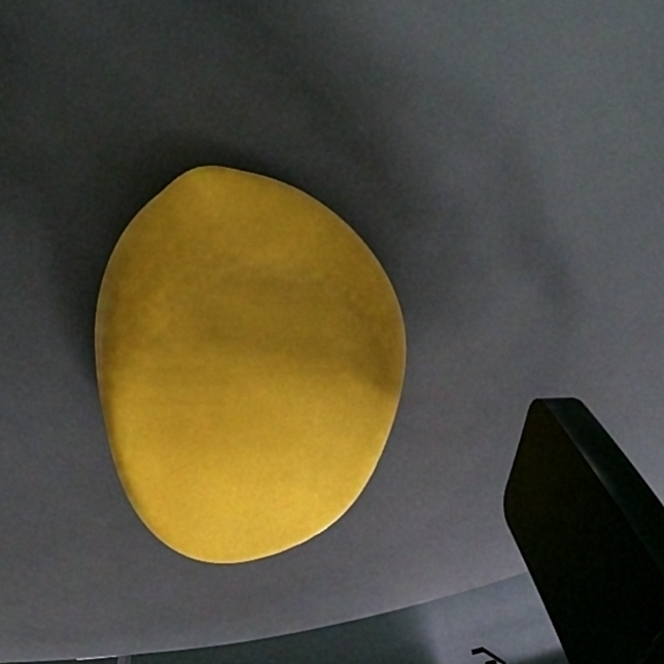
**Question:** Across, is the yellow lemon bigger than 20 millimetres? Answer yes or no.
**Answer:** yes

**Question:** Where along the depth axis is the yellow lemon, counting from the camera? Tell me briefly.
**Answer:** Roughly 73 millimetres.

